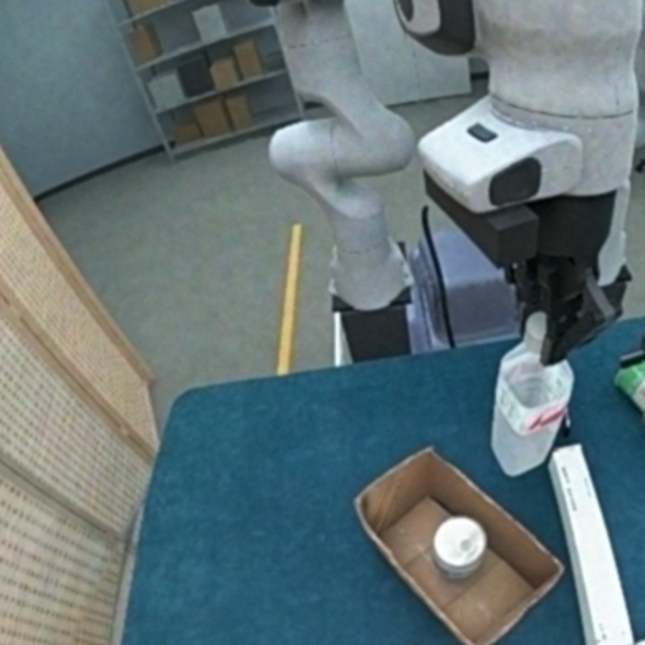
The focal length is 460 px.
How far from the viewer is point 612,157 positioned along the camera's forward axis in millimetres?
196

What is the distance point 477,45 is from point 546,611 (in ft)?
2.111

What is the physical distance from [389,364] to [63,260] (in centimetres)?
124.7

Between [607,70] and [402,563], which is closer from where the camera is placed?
[607,70]

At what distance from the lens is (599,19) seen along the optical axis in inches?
5.75

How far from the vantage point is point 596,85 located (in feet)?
0.564

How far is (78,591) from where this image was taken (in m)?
0.956

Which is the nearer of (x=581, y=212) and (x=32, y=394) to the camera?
(x=581, y=212)

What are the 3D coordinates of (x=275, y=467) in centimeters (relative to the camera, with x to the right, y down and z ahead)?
(-7.9, 24.4, 74.1)

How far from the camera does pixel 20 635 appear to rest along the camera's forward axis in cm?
72.8

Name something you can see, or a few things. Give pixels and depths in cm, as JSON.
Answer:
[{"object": "plastic bottle", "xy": [531, 401], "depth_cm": 36.6}, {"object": "long white box", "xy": [607, 602], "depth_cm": 43.0}, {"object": "cardboard box", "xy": [409, 505], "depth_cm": 62.0}]

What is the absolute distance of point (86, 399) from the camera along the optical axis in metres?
1.242

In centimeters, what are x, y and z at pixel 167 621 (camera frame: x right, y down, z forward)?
(-23.9, 46.4, 57.6)

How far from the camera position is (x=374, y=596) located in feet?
1.829

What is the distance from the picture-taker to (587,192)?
0.693 ft

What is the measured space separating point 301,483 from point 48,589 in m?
0.780

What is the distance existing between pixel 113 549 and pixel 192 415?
0.665 meters

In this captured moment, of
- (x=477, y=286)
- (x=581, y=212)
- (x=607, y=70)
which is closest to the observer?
(x=607, y=70)
